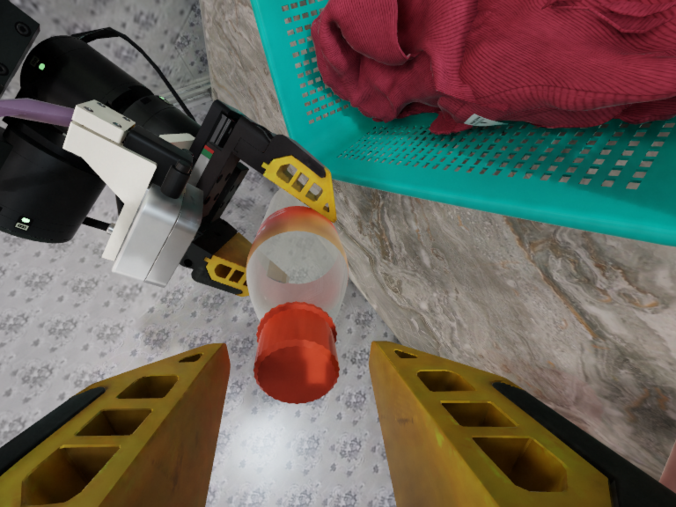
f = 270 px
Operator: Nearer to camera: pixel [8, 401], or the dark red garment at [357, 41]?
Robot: the dark red garment at [357, 41]
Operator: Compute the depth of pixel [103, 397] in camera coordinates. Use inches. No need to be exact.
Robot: 2 inches
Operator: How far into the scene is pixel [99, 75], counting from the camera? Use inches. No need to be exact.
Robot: 6 inches
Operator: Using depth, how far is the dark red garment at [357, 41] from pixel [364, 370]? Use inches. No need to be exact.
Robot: 23 inches
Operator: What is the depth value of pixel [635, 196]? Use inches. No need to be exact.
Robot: 7 inches
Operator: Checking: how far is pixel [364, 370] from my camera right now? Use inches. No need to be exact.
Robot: 24 inches
